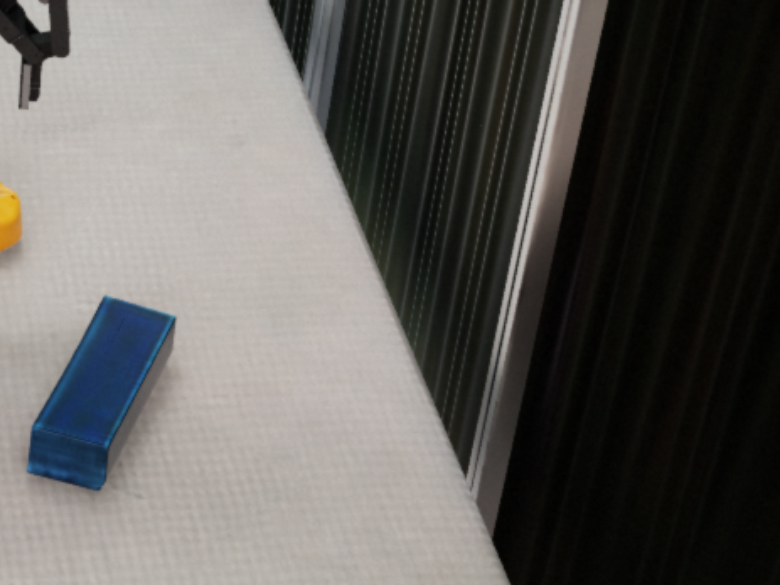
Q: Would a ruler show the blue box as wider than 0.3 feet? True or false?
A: false
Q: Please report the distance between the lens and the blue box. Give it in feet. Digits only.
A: 5.7
